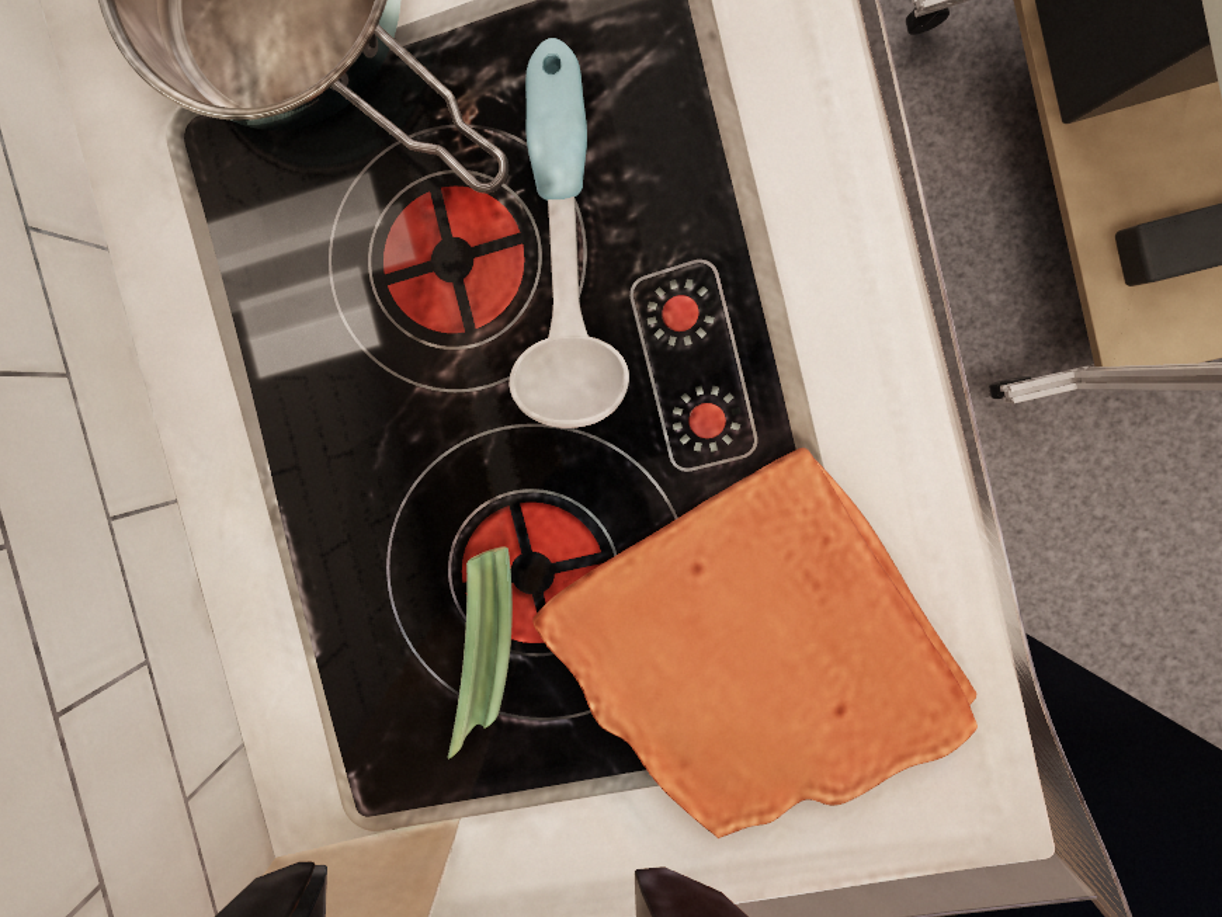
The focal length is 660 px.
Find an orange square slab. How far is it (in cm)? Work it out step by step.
Position in the image: (771, 636)
Edge pixels: (669, 524), (846, 803)
Size in pixels = sqrt((846 - 669)**2 + (803 - 524)**2) = 330 px
True size ~ 10.9 cm
Distance = focal length * true size / size in pixels = 660 * 10.9 / 330 = 21.8 cm
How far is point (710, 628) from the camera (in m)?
0.222
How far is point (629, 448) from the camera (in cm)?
22.8
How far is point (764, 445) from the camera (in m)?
0.222
